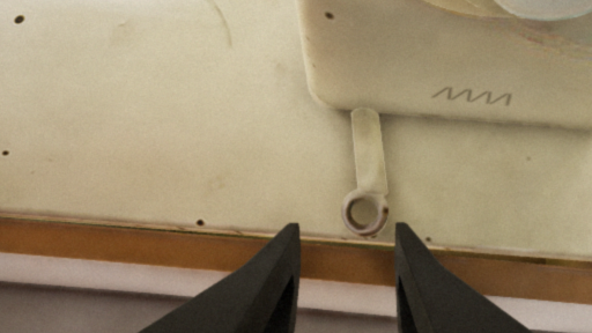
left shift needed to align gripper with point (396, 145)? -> no
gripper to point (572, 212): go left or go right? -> right
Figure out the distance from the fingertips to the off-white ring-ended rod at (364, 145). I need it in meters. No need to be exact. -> 0.03 m
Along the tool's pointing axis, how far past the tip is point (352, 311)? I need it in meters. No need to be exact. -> 0.04 m
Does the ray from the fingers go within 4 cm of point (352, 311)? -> no
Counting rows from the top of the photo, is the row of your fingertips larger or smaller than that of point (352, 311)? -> smaller
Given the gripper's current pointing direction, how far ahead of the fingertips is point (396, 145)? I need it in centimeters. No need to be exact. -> 3 cm
